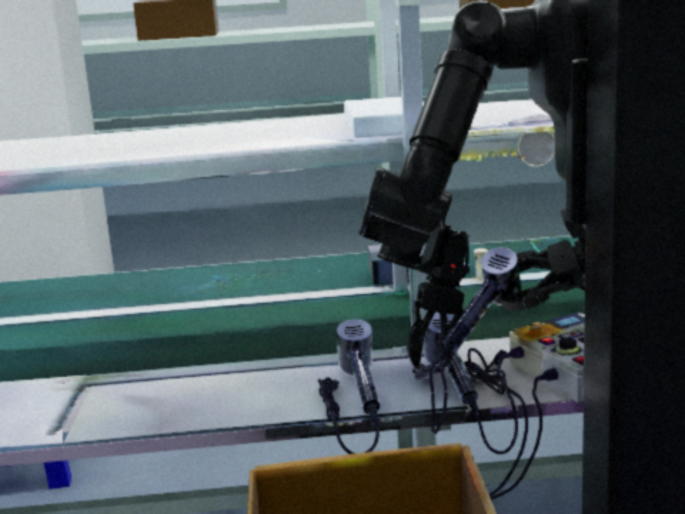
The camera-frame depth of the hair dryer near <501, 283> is 1.82 metres.
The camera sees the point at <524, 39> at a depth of 1.57 metres.
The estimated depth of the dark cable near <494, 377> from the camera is 1.85 metres.
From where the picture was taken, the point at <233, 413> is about 1.83 metres away.
